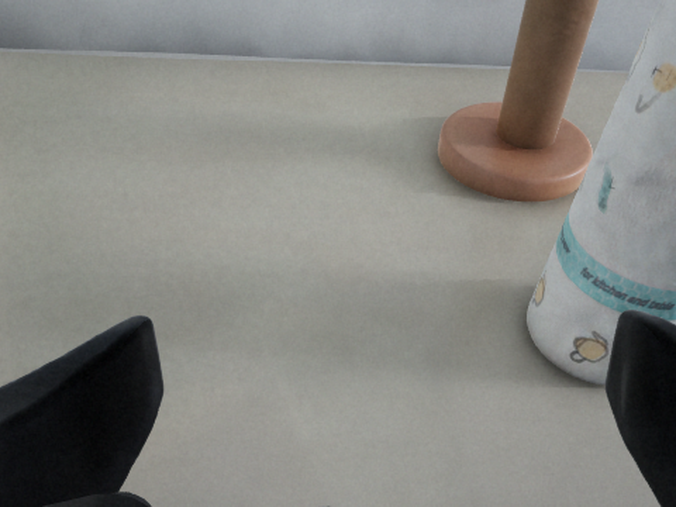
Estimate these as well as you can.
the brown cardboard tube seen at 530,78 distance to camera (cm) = 42.3
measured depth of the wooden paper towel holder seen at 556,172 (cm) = 43.8
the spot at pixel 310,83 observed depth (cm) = 58.7
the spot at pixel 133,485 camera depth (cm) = 27.5
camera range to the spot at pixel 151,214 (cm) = 42.6
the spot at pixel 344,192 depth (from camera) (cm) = 45.1
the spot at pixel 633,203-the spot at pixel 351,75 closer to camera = spot at pixel 633,203
